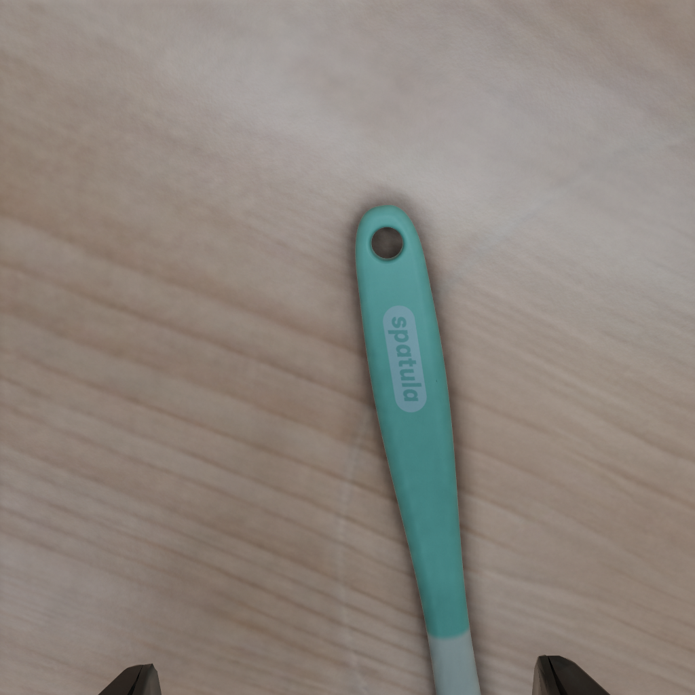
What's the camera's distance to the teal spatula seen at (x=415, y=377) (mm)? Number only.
178
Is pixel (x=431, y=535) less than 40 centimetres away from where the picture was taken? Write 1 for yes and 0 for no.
1
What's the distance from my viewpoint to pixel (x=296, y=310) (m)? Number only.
0.184
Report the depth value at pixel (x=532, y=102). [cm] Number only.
17.6
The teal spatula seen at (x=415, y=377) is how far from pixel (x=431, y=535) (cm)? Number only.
3.8
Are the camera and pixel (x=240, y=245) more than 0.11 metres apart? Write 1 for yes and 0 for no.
1
